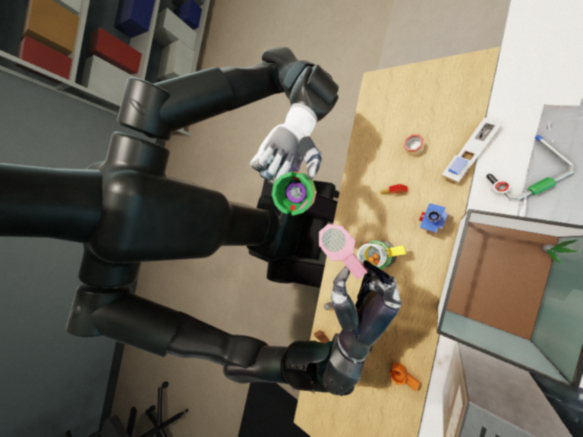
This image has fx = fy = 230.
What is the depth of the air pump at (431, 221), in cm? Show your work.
Real size ~ 5.3 cm
Endpoints: (428, 231), (437, 204)
Size in the image = sqrt((437 - 428)**2 + (231 - 204)**2) = 28 px
Depth = focal length * real size / size in the image = 230 * 5.3 / 28 = 43.5 cm
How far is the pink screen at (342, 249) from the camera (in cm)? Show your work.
Real size ~ 8.5 cm
Endpoints: (323, 227), (363, 274)
Size in the image = sqrt((363 - 323)**2 + (274 - 227)**2) = 62 px
Depth = focal length * real size / size in the image = 230 * 8.5 / 62 = 31.5 cm
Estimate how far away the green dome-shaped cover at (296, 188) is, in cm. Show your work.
Real size ~ 6.4 cm
Endpoints: (278, 207), (308, 177)
Size in the image = sqrt((308 - 278)**2 + (207 - 177)**2) = 42 px
Depth = focal length * real size / size in the image = 230 * 6.4 / 42 = 35.0 cm
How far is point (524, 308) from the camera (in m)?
0.40
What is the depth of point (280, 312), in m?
1.59
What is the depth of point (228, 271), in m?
1.91
